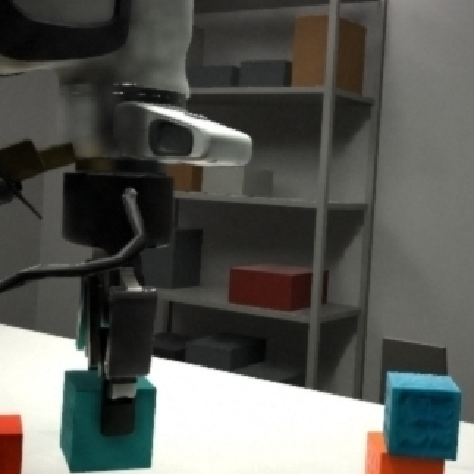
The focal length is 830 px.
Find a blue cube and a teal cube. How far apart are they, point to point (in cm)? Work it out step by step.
Blue cube: at (416, 429), depth ≈ 65.1 cm
Teal cube: at (82, 404), depth ≈ 53.5 cm
Difference in the image plane ≈ 24.2 cm
Depth difference = 65.1 - 53.5 = 11.6 cm
Straight-line distance = sqrt(difference in the image plane^2 + depth difference^2) = sqrt(24.2^2 + 11.6^2) = 26.8 cm
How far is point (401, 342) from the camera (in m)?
1.458
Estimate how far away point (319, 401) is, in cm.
101.5
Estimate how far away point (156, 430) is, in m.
0.858
